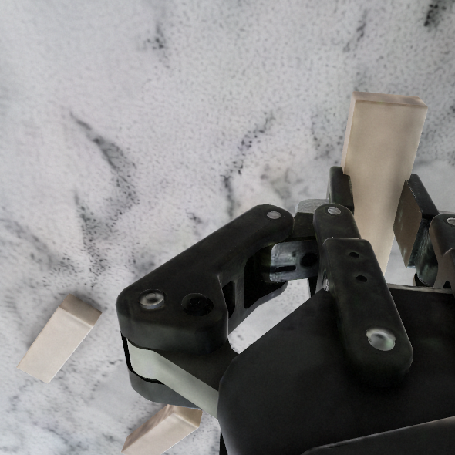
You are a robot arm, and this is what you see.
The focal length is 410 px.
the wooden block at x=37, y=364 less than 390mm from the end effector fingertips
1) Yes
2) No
1)
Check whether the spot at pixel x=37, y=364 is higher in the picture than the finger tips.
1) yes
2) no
2)
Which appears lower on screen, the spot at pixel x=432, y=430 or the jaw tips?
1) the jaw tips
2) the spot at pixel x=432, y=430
2)
